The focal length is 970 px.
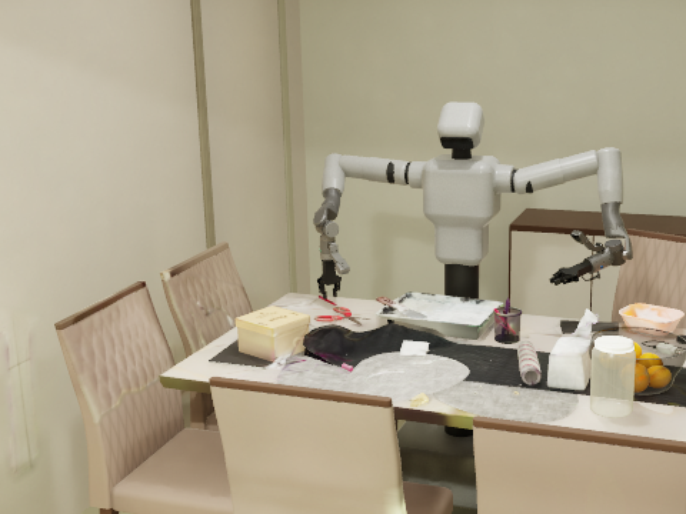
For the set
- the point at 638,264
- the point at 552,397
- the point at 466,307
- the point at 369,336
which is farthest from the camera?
the point at 638,264

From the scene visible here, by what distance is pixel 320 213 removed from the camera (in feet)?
11.52

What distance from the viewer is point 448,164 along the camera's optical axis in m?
3.43

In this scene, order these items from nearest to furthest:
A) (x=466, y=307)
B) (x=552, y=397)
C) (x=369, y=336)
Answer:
(x=552, y=397)
(x=369, y=336)
(x=466, y=307)

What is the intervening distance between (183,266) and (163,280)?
0.12 metres

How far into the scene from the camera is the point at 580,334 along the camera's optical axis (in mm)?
2895

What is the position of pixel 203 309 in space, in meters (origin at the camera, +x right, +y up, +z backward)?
(-0.499, -0.187, -3.500)

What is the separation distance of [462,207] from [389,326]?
56.4 centimetres

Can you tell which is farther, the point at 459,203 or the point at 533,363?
the point at 459,203

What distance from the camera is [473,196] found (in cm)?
340.6

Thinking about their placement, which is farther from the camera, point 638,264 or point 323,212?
point 638,264

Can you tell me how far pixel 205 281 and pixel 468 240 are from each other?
96.5 centimetres

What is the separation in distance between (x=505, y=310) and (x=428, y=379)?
0.45m

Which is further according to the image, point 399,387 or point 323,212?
point 323,212

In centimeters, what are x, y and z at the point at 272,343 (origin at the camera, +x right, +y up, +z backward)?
(-21.7, -26.5, -298.9)

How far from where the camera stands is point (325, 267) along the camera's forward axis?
3.56m

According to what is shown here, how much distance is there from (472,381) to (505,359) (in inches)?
8.34

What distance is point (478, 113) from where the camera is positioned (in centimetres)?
335.1

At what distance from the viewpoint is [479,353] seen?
3040mm

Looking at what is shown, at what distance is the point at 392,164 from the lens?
3563 mm

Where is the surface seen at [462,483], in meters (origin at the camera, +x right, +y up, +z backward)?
(0.438, -0.831, -3.557)

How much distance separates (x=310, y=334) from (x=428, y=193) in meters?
0.73

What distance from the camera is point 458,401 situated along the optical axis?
268.1cm
